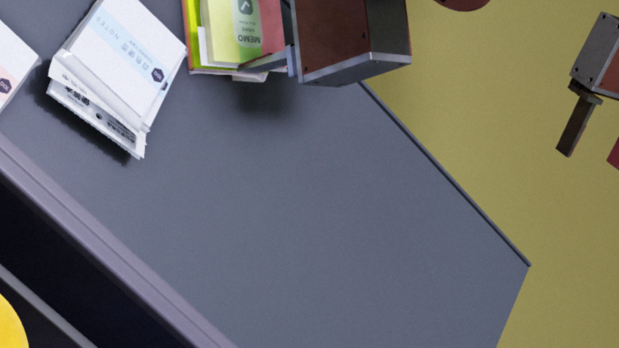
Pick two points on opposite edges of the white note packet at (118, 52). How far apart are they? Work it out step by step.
Actual span ≈ 8.3 cm
Opposite edges: (78, 24), (164, 85)
Span in pixels = √((164 − 78)² + (85 − 24)²) = 105 px
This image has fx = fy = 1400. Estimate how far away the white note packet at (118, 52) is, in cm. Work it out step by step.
Distance from the camera = focal length × actual span ÷ span in pixels = 1400 × 8.3 ÷ 105 = 110.7 cm
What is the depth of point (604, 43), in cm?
158.7
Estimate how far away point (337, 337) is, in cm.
120.6
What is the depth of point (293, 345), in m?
1.17
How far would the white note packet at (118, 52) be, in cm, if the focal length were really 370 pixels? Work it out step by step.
Distance from the camera = focal length × actual span ÷ span in pixels = 370 × 8.3 ÷ 105 = 29.2 cm
